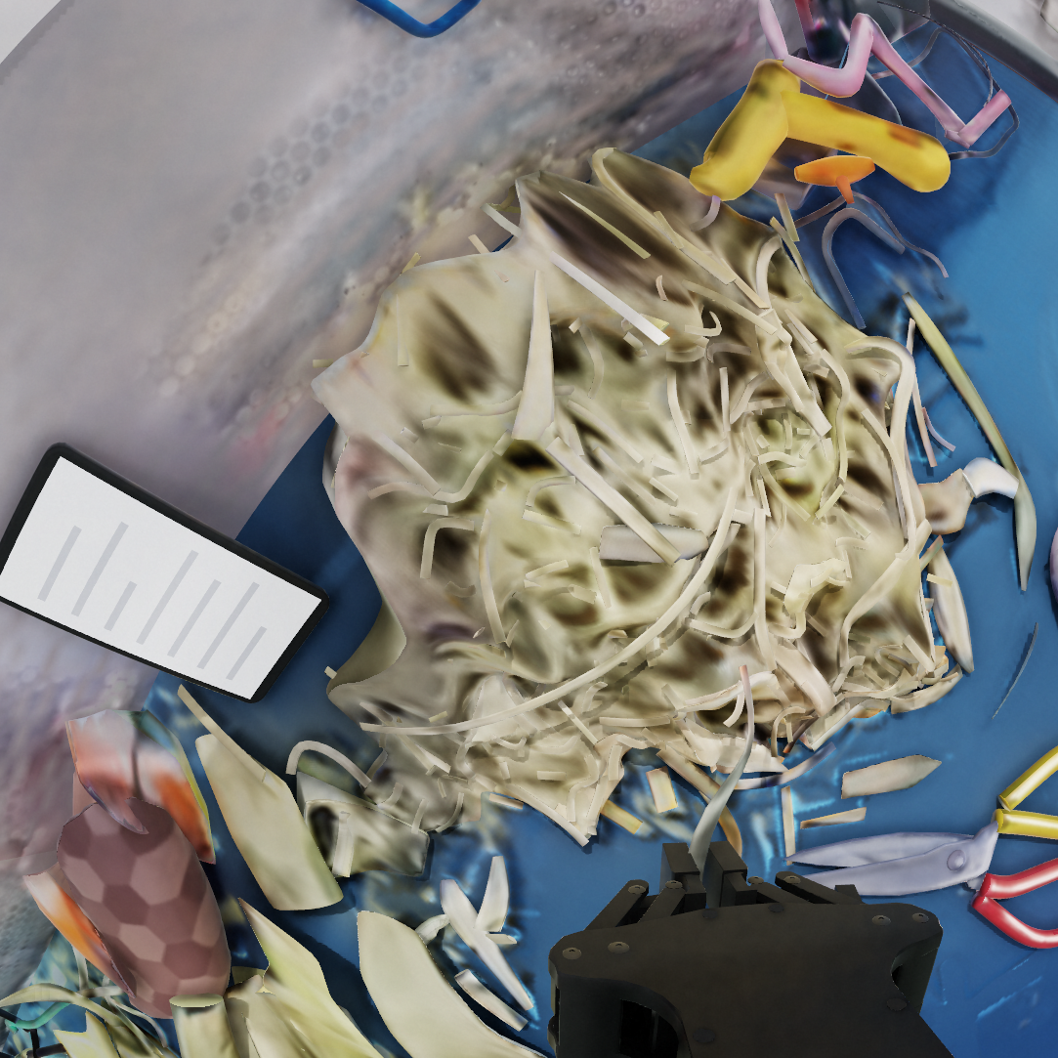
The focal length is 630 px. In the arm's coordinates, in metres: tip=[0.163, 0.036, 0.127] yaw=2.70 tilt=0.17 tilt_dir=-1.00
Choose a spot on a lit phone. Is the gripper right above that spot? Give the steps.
Lit phone: at (78, 523)
Spot straight below the gripper: (678, 794)
Gap right in the image ≈ -0.231 m
Gap up in the image ≈ 0.113 m
Image right, in the arm's axes = (cos(yaw), sin(yaw)) = (cos(2.70), sin(2.70)) = (-0.904, 0.427)
Image up, in the arm's axes = (-sin(yaw), cos(yaw)) = (-0.427, -0.904)
Move = gap right × image right + gap up × image up = -0.231 × (-0.904, 0.427) + 0.113 × (-0.427, -0.904) = (0.161, -0.201) m
Target = tip + move = (0.163, 0.036) + (0.161, -0.201) = (0.324, -0.165) m
Distance to move = √(0.161² + (-0.201)²) = 0.258 m
Lined up (within 0.02 m)? 0.258 ≥ 0.02, so no
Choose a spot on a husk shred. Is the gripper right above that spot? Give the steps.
Husk shred: at (947, 600)
Spot straight below the gripper: (678, 794)
Gap right in the image ≈ 0.127 m
Gap up in the image ≈ 0.087 m
Image right, in the arm's axes = (cos(yaw), sin(yaw)) = (cos(2.70), sin(2.70)) = (-0.904, 0.427)
Image up, in the arm's axes = (-sin(yaw), cos(yaw)) = (-0.427, -0.904)
Move = gap right × image right + gap up × image up = 0.127 × (-0.904, 0.427) + 0.087 × (-0.427, -0.904) = (-0.152, -0.024) m
Target = tip + move = (0.163, 0.036) + (-0.152, -0.024) = (0.011, 0.012) m
Distance to move = √((-0.152)² + (-0.024)²) = 0.154 m
Lined up (within 0.02 m)? 0.154 ≥ 0.02, so no
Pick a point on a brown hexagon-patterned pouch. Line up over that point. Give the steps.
Brown hexagon-patterned pouch: at (182, 927)
Spot straight below the gripper: (678, 794)
Gap right in the image ≈ -0.234 m
Gap up in the image ≈ -0.078 m
Image right, in the arm's axes = (cos(yaw), sin(yaw)) = (cos(2.70), sin(2.70)) = (-0.904, 0.427)
Image up, in the arm's axes = (-sin(yaw), cos(yaw)) = (-0.427, -0.904)
Move = gap right × image right + gap up × image up = -0.234 × (-0.904, 0.427) + (-0.078) × (-0.427, -0.904) = (0.245, -0.029) m
Target = tip + move = (0.163, 0.036) + (0.245, -0.029) = (0.408, 0.007) m
Distance to move = √(0.245² + (-0.029)²) = 0.247 m
Lined up already (within 0.02 m)? 0.247 ≥ 0.02, so no
